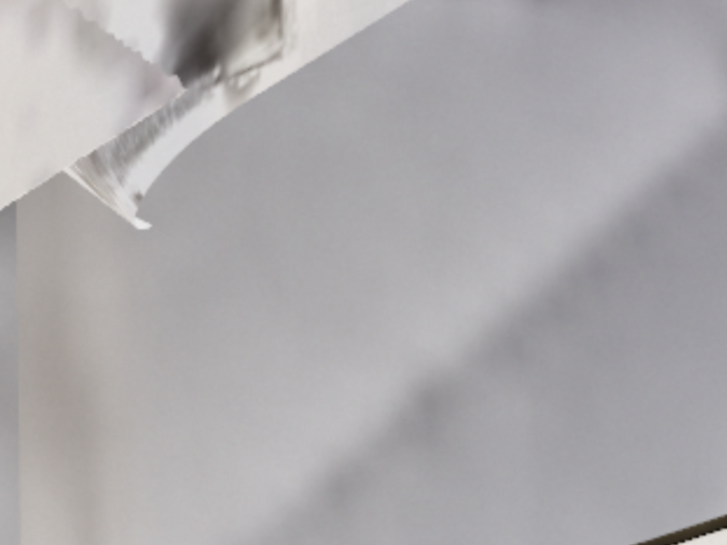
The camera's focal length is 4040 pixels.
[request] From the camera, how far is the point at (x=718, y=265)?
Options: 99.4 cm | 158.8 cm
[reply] 99.4 cm
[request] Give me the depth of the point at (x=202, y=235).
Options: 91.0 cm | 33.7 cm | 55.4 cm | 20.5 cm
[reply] 91.0 cm
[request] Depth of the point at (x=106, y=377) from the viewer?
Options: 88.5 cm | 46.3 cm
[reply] 88.5 cm
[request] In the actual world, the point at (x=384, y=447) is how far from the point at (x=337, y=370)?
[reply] 2.1 cm
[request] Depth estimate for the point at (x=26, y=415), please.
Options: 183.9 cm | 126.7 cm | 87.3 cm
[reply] 87.3 cm
